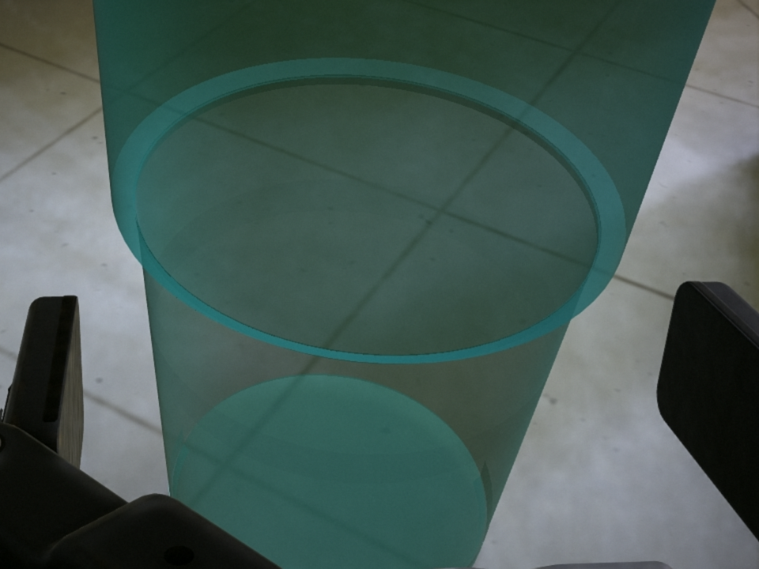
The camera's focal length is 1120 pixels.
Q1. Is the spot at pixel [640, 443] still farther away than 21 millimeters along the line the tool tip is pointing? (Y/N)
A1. Y

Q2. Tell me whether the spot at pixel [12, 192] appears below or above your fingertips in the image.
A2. The spot at pixel [12, 192] appears above the fingertips in the image.

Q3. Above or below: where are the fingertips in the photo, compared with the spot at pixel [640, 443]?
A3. In the photo, the fingertips are above the spot at pixel [640, 443].

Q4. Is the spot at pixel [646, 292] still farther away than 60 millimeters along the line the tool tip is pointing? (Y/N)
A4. Y

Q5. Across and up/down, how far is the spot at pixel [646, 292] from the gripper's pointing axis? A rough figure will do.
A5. Move 9 centimeters right and 5 centimeters down.

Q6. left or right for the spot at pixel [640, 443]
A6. I'm going with right.

